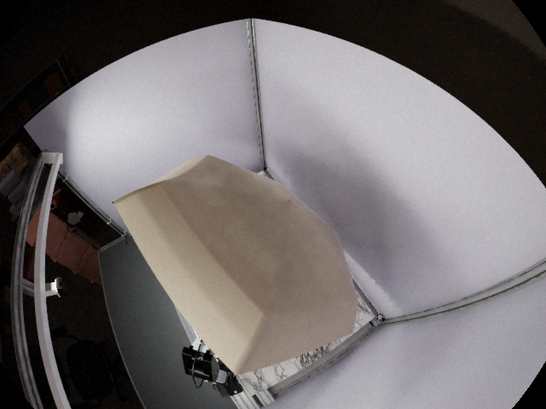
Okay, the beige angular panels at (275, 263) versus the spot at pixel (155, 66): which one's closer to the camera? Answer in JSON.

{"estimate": "beige angular panels at (275, 263)"}

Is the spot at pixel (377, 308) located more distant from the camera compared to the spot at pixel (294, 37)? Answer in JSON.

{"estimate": true}

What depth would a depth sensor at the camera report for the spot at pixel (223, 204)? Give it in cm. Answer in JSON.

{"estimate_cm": 48.6}

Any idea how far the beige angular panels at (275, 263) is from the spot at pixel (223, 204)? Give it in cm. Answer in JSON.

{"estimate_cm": 17.8}

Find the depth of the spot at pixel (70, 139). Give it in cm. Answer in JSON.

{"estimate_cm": 61.0}

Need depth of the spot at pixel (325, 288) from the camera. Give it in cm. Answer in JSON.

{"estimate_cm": 49.0}

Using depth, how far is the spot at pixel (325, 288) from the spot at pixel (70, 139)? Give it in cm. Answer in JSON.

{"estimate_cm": 111.3}

